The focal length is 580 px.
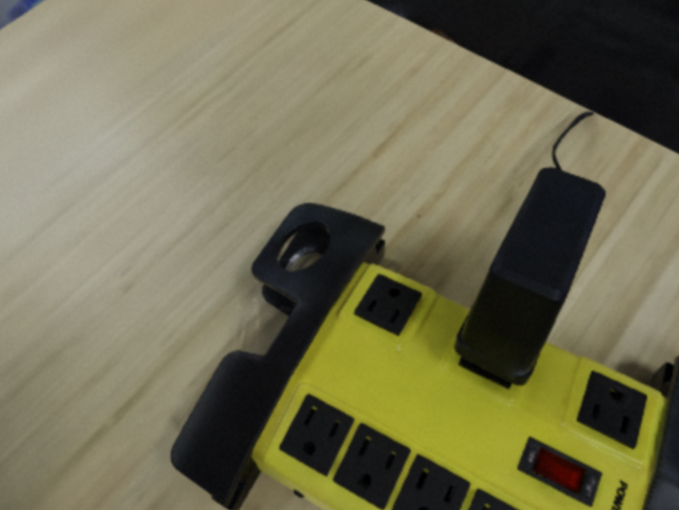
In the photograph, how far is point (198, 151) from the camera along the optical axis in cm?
40.7

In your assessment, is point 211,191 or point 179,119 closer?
point 211,191

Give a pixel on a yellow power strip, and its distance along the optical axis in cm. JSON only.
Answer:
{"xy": [468, 501], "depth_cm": 25.0}

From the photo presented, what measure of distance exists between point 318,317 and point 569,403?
124 mm

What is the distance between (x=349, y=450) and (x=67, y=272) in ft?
0.716

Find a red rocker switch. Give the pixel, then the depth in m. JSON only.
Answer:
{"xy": [575, 477], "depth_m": 0.249}

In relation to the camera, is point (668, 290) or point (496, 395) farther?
point (668, 290)

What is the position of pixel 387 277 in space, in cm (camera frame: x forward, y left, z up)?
(30.5, -2.5, -1.2)

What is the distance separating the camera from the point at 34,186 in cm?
40.3

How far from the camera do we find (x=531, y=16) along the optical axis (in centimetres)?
164.4

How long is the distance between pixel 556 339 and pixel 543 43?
4.861ft

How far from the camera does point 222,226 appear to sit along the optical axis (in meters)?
0.376

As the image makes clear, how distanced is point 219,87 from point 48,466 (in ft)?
0.902

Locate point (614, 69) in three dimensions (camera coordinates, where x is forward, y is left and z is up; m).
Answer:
(1.524, -0.728, 0.491)

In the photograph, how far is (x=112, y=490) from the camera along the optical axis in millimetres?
305

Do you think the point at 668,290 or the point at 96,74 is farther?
the point at 96,74

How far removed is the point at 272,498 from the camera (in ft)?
0.974

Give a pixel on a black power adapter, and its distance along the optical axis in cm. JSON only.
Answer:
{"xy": [526, 320], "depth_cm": 22.8}

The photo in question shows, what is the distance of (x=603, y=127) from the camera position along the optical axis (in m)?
0.391

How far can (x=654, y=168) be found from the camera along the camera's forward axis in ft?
1.222
